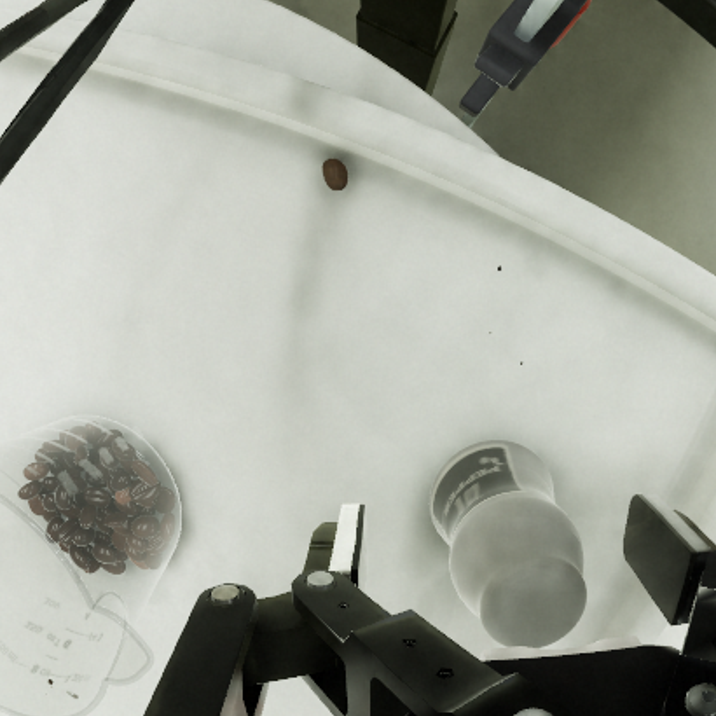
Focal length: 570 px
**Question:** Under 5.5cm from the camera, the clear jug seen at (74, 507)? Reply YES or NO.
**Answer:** NO

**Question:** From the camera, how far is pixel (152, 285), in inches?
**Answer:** Around 7.3in

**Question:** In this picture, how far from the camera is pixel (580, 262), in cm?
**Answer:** Around 17.5cm

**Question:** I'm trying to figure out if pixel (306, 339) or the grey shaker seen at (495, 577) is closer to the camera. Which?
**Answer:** The grey shaker seen at (495, 577)

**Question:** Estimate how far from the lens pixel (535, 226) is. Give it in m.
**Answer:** Around 0.163m

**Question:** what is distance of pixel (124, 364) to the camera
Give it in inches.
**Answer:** Around 7.5in

